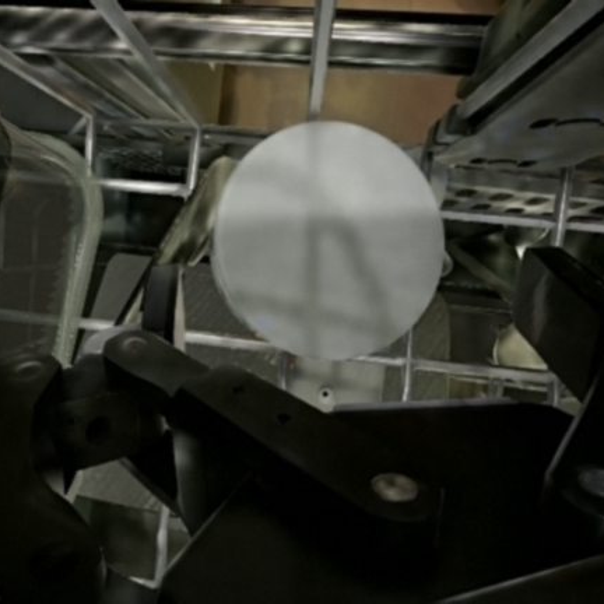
Q: Is the width of the small white ramekin at (x=332, y=202) above 10cm?
A: no
Q: how far between the small white ramekin at (x=332, y=202) and the dishwasher rack at (x=523, y=56)
A: 7.5cm
Q: Need the farther of the small white ramekin at (x=332, y=202) and the dishwasher rack at (x=523, y=56) from the camera.
A: the small white ramekin
